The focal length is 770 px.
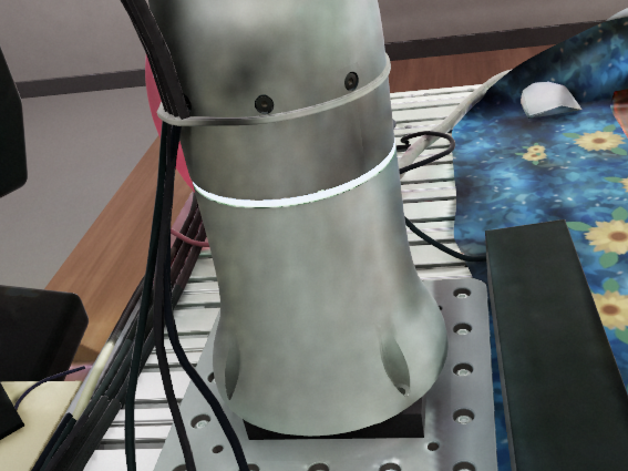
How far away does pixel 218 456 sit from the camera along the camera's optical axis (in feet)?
1.63

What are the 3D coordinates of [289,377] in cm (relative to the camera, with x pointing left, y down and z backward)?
(1.5, 8.6, -46.1)

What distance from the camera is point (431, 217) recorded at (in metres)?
0.74

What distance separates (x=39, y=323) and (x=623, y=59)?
946mm

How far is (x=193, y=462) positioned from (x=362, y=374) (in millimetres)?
111

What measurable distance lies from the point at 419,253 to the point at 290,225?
0.30 metres

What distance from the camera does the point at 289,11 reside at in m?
0.37

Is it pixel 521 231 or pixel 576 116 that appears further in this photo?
pixel 576 116

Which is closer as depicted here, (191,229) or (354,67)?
(354,67)

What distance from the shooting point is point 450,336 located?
1.835 feet

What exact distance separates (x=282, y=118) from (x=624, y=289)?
0.35 metres

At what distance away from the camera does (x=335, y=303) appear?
441 mm

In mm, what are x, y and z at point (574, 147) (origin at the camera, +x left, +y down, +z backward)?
(-279, -94, -813)

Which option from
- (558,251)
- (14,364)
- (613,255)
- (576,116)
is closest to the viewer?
(558,251)

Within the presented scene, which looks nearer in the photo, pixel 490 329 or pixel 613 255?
pixel 490 329

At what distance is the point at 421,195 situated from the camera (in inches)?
30.71

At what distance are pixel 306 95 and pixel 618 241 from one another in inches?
15.33

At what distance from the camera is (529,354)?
1.560 feet

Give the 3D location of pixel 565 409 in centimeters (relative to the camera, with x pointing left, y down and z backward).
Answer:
(-14.4, 10.0, -43.1)

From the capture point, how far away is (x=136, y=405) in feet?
1.94

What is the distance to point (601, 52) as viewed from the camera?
90.3 cm

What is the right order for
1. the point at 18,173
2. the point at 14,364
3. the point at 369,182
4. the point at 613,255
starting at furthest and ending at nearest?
1. the point at 14,364
2. the point at 18,173
3. the point at 613,255
4. the point at 369,182

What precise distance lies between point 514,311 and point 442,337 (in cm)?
5.4
